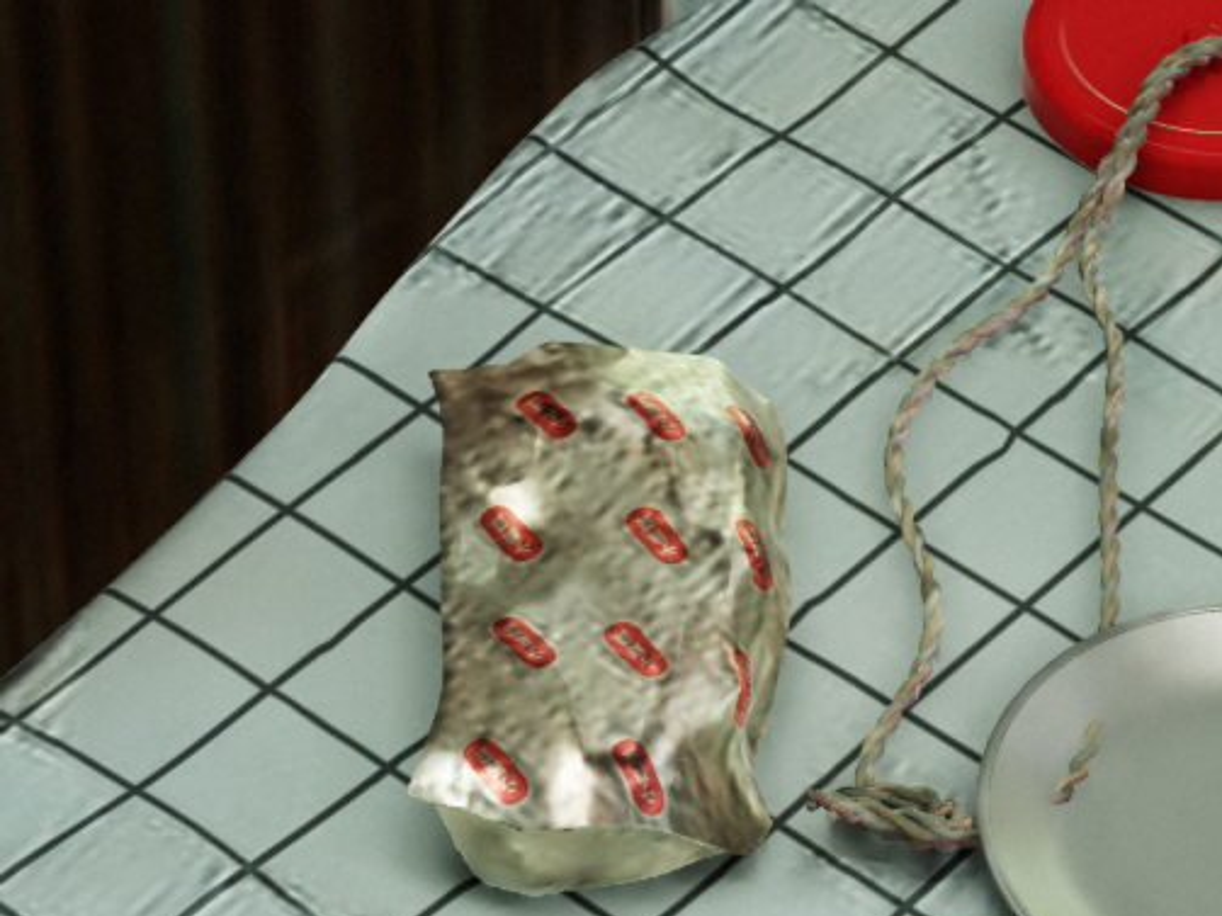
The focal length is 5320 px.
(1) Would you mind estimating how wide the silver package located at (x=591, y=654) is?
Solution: From the image, the width of the silver package located at (x=591, y=654) is estimated at 8 cm.
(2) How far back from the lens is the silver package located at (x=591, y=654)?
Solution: In this image, the depth of the silver package located at (x=591, y=654) is roughly 116 cm.
